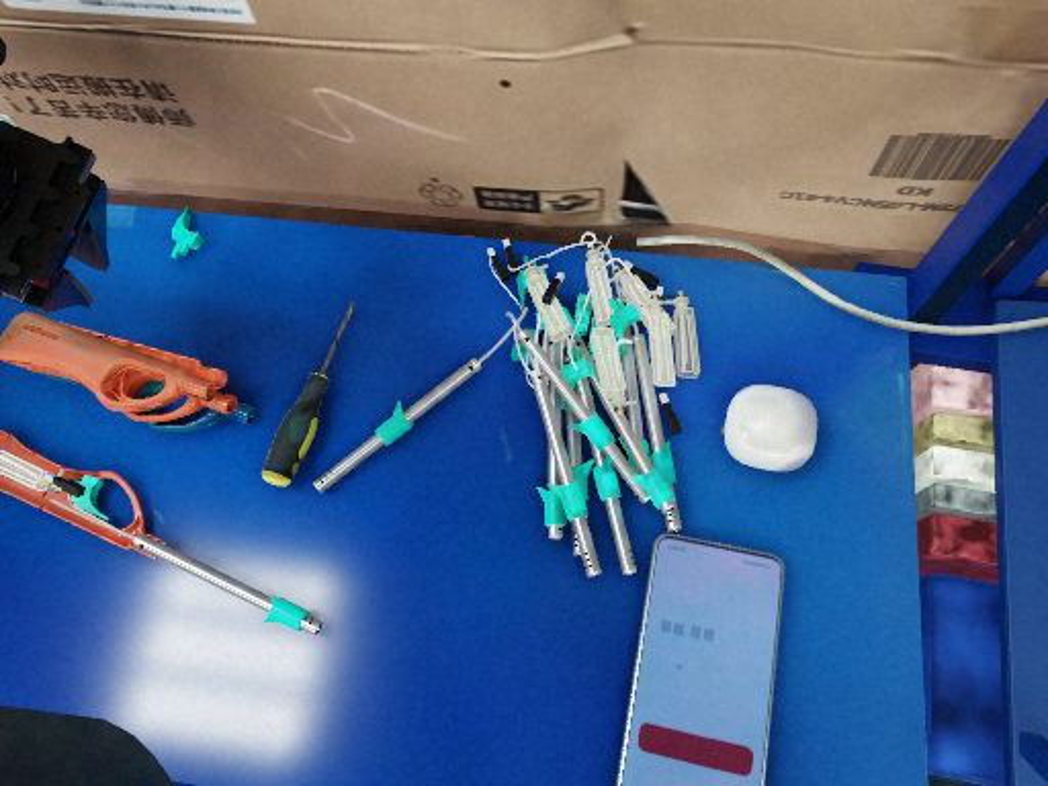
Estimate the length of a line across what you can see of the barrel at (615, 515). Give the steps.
Real size ≈ 7.8 cm
Edge pixels: (599, 450), (630, 575)
Size in pixels = √((630 − 599)² + (575 − 450)²) = 129 px
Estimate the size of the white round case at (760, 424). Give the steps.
Real size ≈ 5.4 cm
Edge pixels: (727, 416), (816, 439)
Size in pixels = √((816 − 727)² + (439 − 416)²) = 92 px
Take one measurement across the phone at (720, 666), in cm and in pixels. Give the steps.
Real size ≈ 7.9 cm
Edge pixels: (634, 658), (775, 672)
Size in pixels = √((775 − 634)² + (672 − 658)²) = 142 px
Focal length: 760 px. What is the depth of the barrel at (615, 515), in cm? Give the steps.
Distance = focal length × real size ÷ size in pixels = 760 × 7.8 ÷ 129 = 46.0 cm
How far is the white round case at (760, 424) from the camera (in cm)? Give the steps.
Distance = focal length × real size ÷ size in pixels = 760 × 5.4 ÷ 92 = 44.6 cm
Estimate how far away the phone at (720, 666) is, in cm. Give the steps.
Distance = focal length × real size ÷ size in pixels = 760 × 7.9 ÷ 142 = 42.3 cm
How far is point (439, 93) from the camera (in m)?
0.43
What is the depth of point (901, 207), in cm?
49.5
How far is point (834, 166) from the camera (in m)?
0.47
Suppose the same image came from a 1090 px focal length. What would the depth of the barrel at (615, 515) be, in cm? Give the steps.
Distance = focal length × real size ÷ size in pixels = 1090 × 7.8 ÷ 129 = 65.9 cm
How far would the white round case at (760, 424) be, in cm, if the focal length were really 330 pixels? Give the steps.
Distance = focal length × real size ÷ size in pixels = 330 × 5.4 ÷ 92 = 19.4 cm
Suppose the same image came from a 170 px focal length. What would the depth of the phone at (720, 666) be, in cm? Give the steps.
Distance = focal length × real size ÷ size in pixels = 170 × 7.9 ÷ 142 = 9.5 cm
